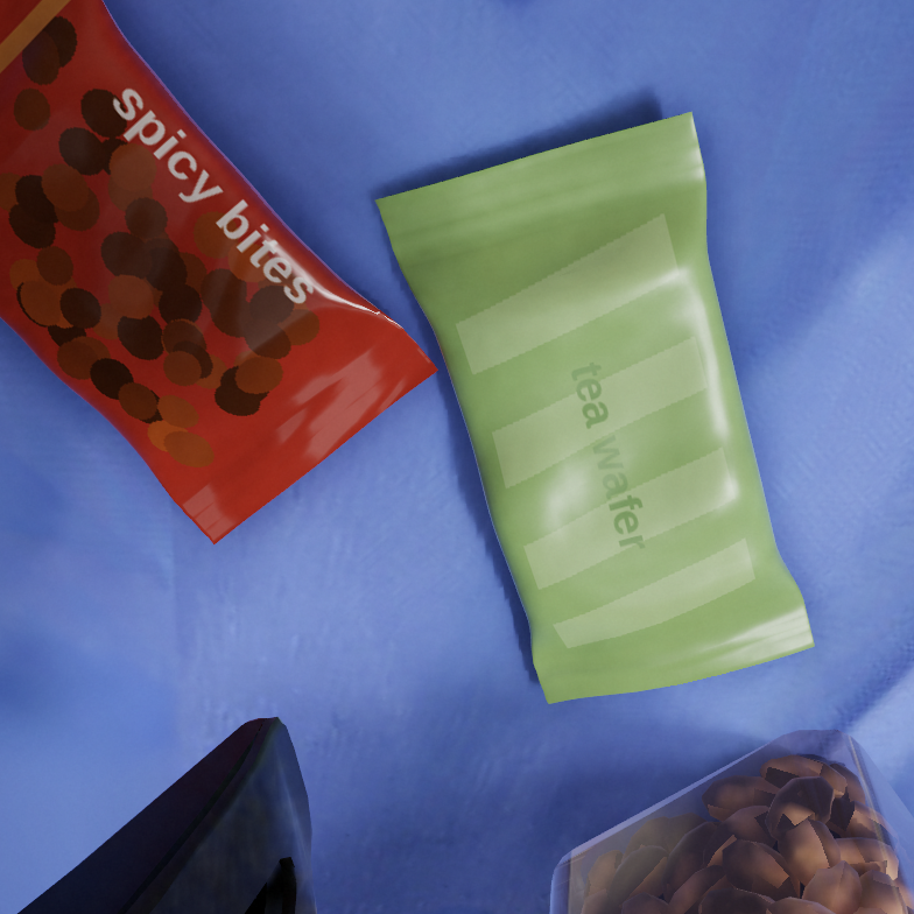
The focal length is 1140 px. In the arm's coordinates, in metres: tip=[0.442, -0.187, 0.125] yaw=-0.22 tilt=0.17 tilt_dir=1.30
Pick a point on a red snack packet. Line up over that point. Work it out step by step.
Red snack packet: pixel (25, 209)
Where the gripper would land: (611, 393)
Offset right in the image ≈ -0.092 m
Offset up in the image ≈ 0.036 m
Image right, in the arm's axes = (cos(yaw), sin(yaw)) = (cos(-0.22), sin(-0.22)) = (0.976, -0.218)
Image up, in the arm's axes = (-sin(yaw), cos(yaw)) = (0.218, 0.976)
Move = offset right × image right + offset up × image up = -0.092 × (0.976, -0.218) + 0.036 × (0.218, 0.976) = (-0.082, 0.055) m
Goal = tip + move = (0.442, -0.187) + (-0.082, 0.055) = (0.360, -0.132) m
Distance to move = √((-0.082)² + 0.055²) = 0.099 m
Lined up to begin with (within 0.02 m)? 0.099 ≥ 0.02, so no
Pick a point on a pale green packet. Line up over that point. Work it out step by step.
Pale green packet: pixel (522, 264)
Where the gripper would land: (611, 393)
Offset right in the image ≈ -0.013 m
Offset up in the image ≈ 0.022 m
Image right, in the arm's axes = (cos(yaw), sin(yaw)) = (cos(-0.22), sin(-0.22)) = (0.976, -0.218)
Image up, in the arm's axes = (-sin(yaw), cos(yaw)) = (0.218, 0.976)
Move = offset right × image right + offset up × image up = -0.013 × (0.976, -0.218) + 0.022 × (0.218, 0.976) = (-0.008, 0.024) m
Goal = tip + move = (0.442, -0.187) + (-0.008, 0.024) = (0.434, -0.163) m
Distance to move = √((-0.008)² + 0.024²) = 0.025 m
Lined up to begin with (within 0.02 m)? 0.025 ≥ 0.02, so no
